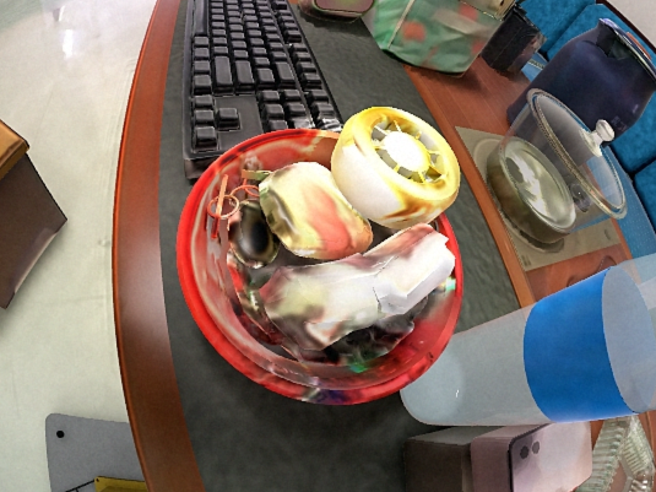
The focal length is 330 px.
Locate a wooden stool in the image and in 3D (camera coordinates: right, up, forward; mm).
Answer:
(7, 196), at (-653, 109, 441)

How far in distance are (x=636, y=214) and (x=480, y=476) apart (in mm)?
1374

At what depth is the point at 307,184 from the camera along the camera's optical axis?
0.185 meters

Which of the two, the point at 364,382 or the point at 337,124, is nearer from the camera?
the point at 364,382

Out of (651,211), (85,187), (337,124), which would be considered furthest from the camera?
(651,211)

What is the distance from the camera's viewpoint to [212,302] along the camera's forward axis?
16.3 centimetres

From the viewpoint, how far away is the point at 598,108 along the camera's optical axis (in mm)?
305

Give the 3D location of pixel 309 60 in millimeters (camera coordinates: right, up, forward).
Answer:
(-19, 182, 289)

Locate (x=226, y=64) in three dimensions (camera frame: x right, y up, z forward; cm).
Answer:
(-9.3, 16.5, 25.9)

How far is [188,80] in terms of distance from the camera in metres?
0.252

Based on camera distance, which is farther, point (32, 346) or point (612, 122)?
point (32, 346)

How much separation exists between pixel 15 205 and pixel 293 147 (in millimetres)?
689

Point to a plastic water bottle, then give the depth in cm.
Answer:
(644, 360), 6.5 cm

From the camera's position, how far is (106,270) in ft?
2.206

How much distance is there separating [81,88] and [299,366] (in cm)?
128.5

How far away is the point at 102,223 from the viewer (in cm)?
71.5

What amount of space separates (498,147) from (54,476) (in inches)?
38.94

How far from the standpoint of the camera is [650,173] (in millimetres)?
914

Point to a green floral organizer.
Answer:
(449, 36)

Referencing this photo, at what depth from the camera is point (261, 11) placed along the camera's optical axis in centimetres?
31.9

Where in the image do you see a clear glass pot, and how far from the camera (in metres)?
(553, 161), 0.253 metres
